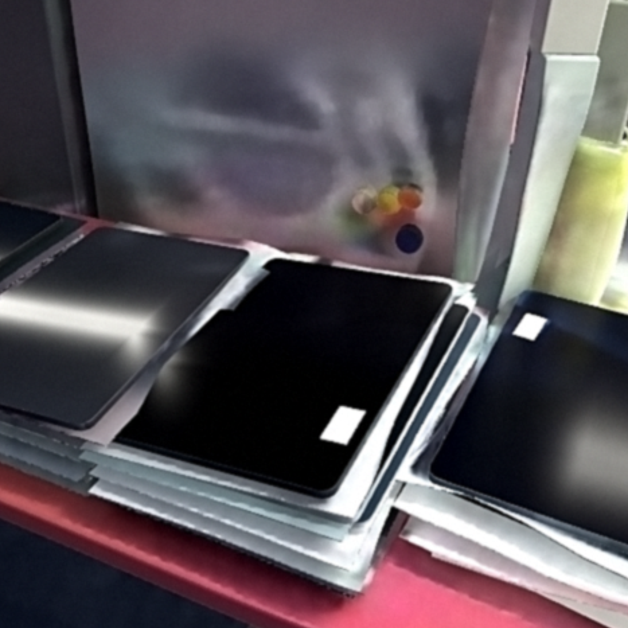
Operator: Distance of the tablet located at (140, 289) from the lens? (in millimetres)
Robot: 699 mm
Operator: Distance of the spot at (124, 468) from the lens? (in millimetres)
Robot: 543 mm
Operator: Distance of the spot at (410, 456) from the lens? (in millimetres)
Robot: 562 mm
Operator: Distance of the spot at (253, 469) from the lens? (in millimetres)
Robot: 508 mm
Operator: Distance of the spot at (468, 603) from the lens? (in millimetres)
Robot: 515 mm
